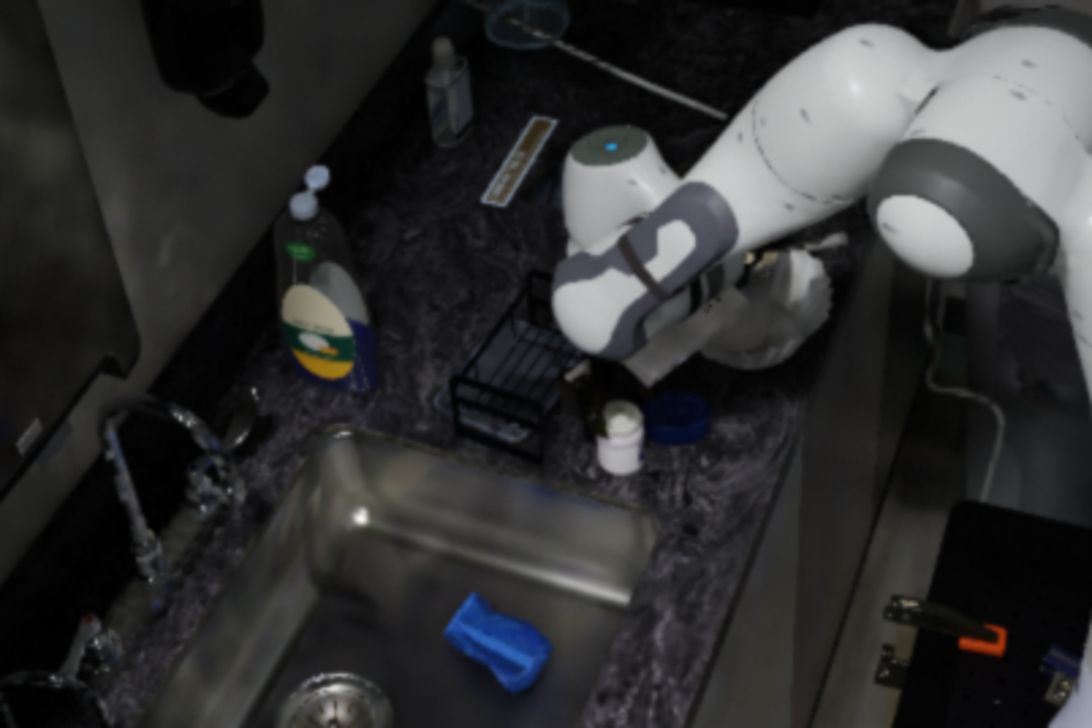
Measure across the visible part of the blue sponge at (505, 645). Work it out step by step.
Actual span ≈ 11.3 cm
Edges: (459, 608), (540, 673)
Span in the image = sqrt((540 - 459)^2 + (673 - 608)^2) = 104 px
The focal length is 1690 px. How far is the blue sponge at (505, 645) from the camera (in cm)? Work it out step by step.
Depth = focal length * actual span / span in the image = 1690 * 11.3 / 104 = 183.6 cm
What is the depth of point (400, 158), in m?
2.192
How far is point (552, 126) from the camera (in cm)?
219.7
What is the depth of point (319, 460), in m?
1.857
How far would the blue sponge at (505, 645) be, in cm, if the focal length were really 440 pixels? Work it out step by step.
Depth = focal length * actual span / span in the image = 440 * 11.3 / 104 = 47.8 cm
